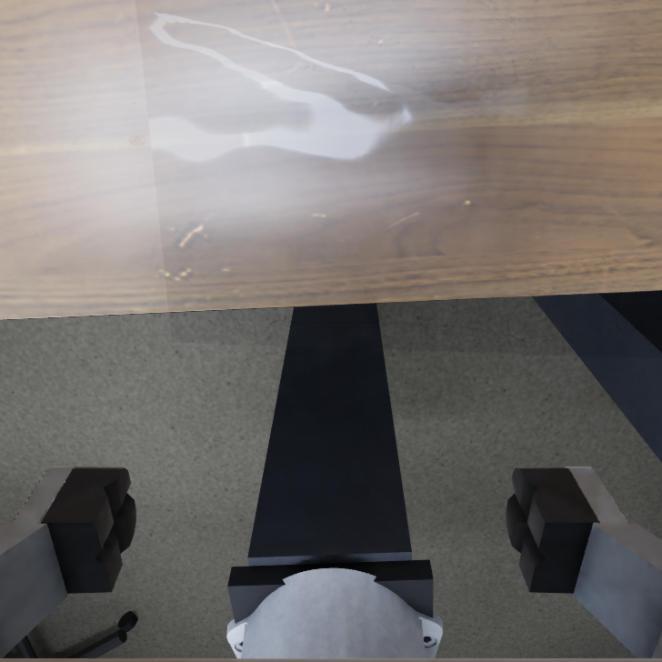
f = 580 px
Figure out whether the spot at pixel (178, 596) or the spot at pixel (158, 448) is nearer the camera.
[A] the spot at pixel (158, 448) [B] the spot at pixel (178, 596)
A
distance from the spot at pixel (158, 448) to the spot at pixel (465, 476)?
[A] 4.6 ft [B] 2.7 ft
B
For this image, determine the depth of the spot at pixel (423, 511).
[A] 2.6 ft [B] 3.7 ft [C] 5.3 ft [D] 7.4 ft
C
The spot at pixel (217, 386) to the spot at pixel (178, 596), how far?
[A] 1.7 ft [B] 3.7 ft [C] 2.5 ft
C
